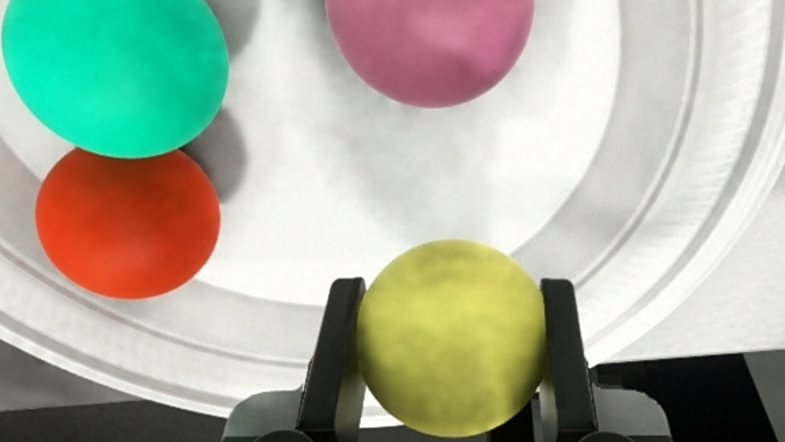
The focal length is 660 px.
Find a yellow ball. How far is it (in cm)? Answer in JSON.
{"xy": [460, 346], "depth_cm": 11.5}
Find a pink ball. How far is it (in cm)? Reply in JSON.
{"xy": [428, 39], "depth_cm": 11.1}
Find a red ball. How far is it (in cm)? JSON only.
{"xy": [120, 207], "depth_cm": 14.2}
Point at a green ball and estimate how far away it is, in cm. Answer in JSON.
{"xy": [118, 40], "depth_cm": 11.6}
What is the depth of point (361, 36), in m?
0.114
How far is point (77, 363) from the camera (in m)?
0.190
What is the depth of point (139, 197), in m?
0.144
